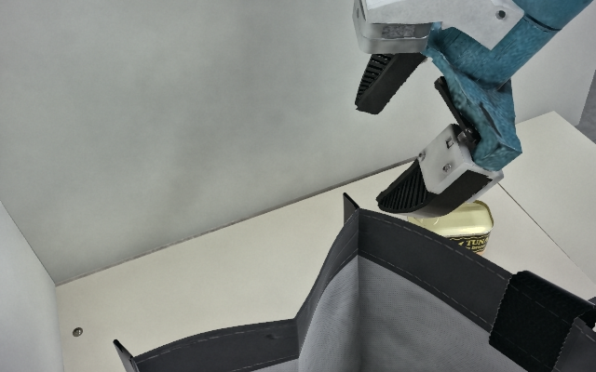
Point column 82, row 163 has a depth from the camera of 65 cm.
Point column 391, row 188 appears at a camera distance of 42 cm.
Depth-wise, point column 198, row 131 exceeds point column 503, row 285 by 46 cm.
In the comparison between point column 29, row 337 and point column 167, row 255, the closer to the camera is point column 29, row 337.
